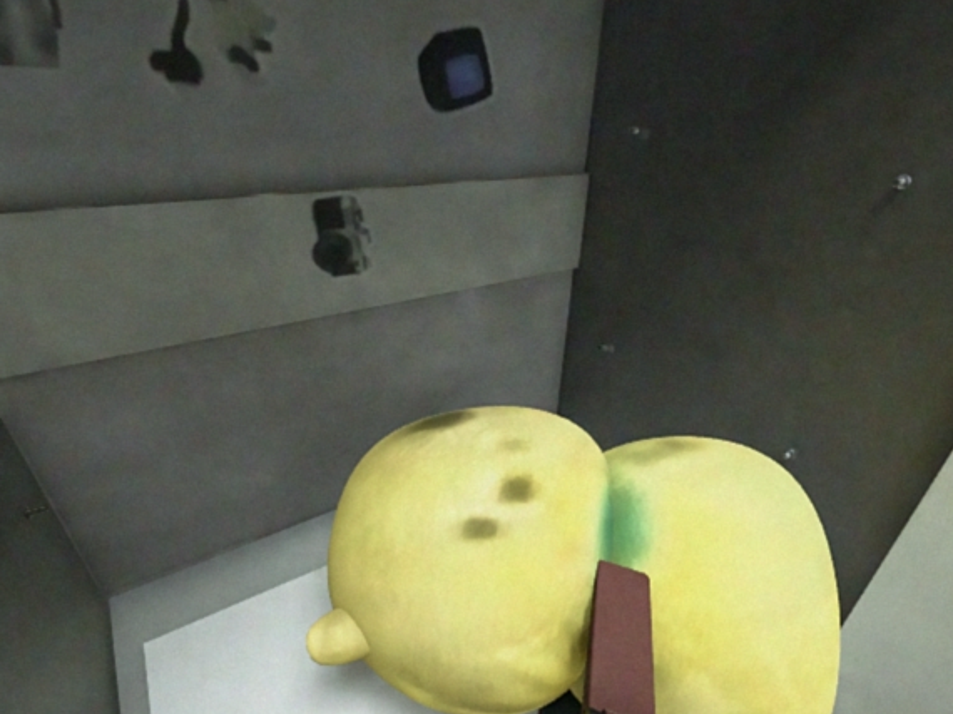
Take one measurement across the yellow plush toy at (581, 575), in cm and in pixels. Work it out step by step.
Physical size ≈ 20.4 cm
Opposite edges: (339, 500), (839, 655)
Apparent size = √((839 − 339)² + (655 − 500)²) = 523 px
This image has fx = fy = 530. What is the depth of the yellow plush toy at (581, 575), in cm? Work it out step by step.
Depth = focal length × physical size ÷ apparent size = 530 × 20.4 ÷ 523 = 20.7 cm
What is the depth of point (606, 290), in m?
0.42
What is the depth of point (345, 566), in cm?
21.4
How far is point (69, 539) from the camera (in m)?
0.30
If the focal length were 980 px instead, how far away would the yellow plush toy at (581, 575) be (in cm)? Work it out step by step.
Depth = focal length × physical size ÷ apparent size = 980 × 20.4 ÷ 523 = 38.2 cm
